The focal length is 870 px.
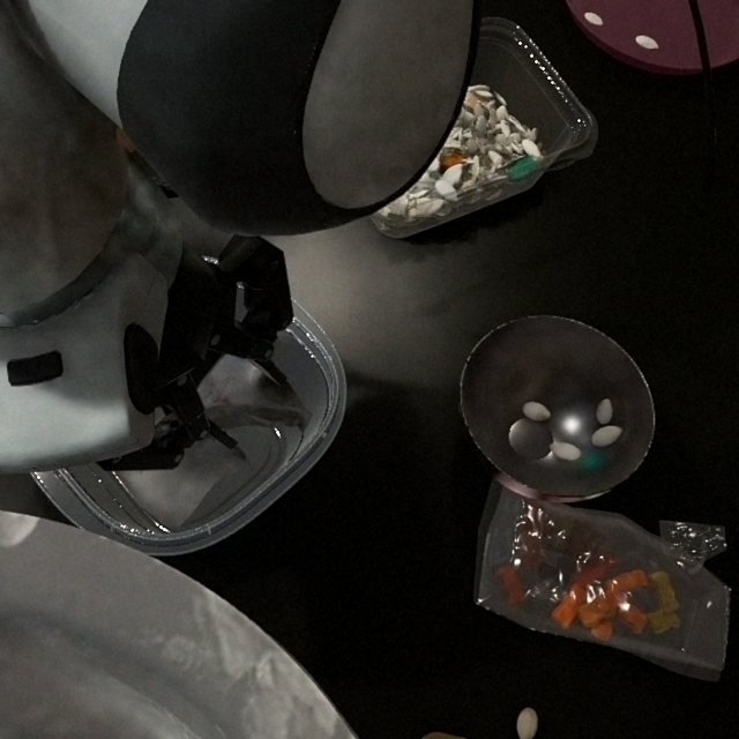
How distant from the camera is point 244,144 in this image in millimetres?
203

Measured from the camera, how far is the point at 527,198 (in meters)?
0.675

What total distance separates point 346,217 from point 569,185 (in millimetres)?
494

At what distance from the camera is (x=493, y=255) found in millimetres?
647

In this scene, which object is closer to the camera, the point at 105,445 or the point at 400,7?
the point at 400,7

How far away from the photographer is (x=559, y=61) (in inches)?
29.44

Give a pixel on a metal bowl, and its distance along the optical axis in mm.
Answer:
[492, 401], 578 mm

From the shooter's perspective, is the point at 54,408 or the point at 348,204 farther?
the point at 54,408

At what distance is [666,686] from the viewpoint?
517 mm

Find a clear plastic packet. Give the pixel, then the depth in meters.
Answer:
(602, 596), 0.509 meters

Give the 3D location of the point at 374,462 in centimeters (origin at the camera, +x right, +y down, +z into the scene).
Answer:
(0.3, 6.0, 56.1)

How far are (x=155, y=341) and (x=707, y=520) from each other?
1.324 ft

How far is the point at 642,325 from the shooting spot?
2.077 feet

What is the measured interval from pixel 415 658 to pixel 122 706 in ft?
0.862

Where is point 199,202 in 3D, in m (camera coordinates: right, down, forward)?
(-0.044, -0.043, 0.224)

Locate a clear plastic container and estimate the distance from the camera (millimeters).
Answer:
(509,66), 672 millimeters

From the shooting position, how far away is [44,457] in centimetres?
30.3

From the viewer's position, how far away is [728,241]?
0.677m

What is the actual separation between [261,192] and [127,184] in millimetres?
107
